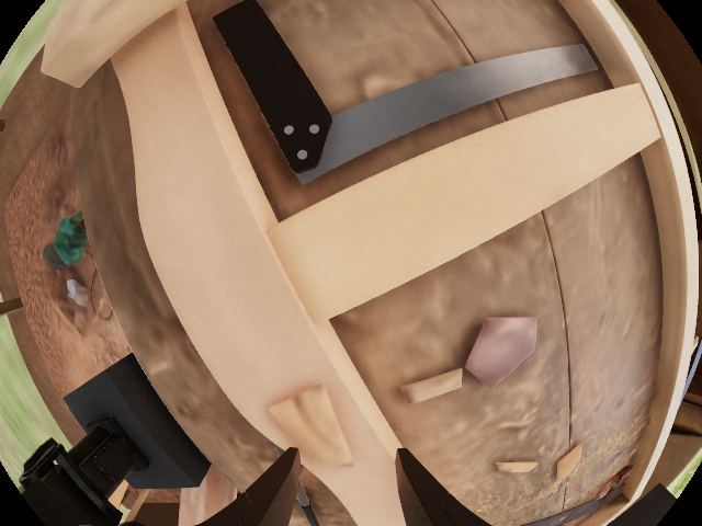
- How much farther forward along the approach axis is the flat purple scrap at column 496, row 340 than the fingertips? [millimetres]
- 48 mm.
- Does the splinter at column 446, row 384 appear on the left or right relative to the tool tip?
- Right.
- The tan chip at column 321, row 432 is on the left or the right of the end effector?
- Left.
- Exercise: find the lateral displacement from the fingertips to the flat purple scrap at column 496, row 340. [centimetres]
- Right: 8.6 cm.
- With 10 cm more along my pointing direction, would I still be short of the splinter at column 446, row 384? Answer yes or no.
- No.
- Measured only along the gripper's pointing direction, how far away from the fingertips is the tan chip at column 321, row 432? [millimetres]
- 15 mm.
